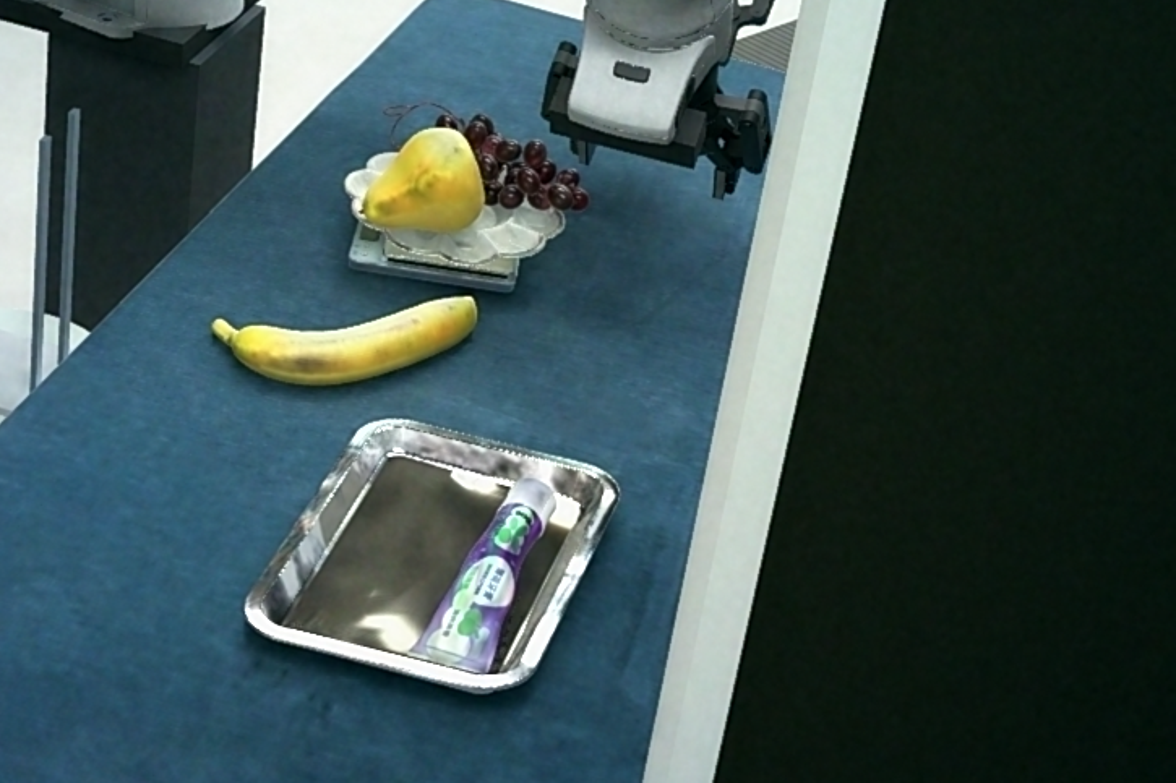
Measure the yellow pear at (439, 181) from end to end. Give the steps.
Physical span: about 7.8 cm
Endpoints: (401, 228), (470, 146)
Span in the image = sqrt((470 - 401)^2 + (228 - 146)^2) = 107 px
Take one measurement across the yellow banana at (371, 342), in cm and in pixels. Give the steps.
Physical span: about 16.8 cm
Endpoints: (235, 355), (466, 334)
Span in the image = sqrt((466 - 235)^2 + (355 - 334)^2) = 232 px
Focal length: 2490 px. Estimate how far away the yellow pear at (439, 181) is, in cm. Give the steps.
Depth = focal length * physical span / span in the image = 2490 * 7.8 / 107 = 181.5 cm
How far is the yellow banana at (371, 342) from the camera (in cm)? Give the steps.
Depth = focal length * physical span / span in the image = 2490 * 16.8 / 232 = 180.3 cm
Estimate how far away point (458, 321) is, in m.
1.76
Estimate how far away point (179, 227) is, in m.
2.18
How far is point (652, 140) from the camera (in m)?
1.45
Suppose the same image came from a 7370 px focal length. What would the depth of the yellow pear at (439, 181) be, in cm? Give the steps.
Depth = focal length * physical span / span in the image = 7370 * 7.8 / 107 = 537.3 cm
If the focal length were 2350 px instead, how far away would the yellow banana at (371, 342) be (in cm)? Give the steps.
Depth = focal length * physical span / span in the image = 2350 * 16.8 / 232 = 170.2 cm
